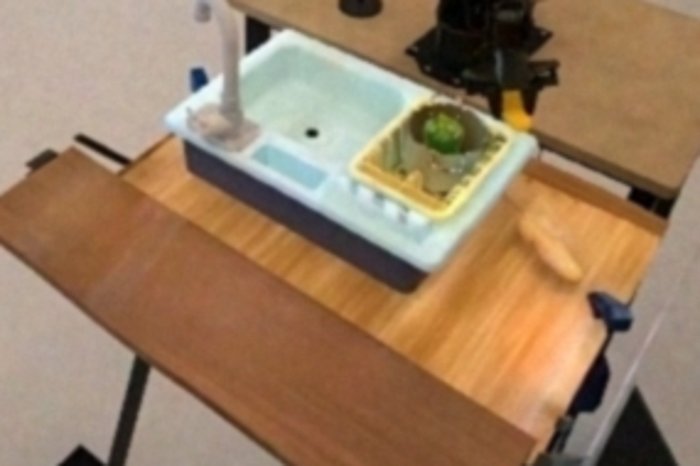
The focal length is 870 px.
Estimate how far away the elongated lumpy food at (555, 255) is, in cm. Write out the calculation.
Physical span ≈ 9.7 cm
Edge pixels: (520, 220), (581, 281)
Span in the image = sqrt((581 - 520)^2 + (281 - 220)^2) = 86 px
Depth = focal length * physical span / span in the image = 870 * 9.7 / 86 = 98.1 cm
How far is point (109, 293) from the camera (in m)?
0.871
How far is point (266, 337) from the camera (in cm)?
83.1
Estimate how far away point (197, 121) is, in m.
1.013
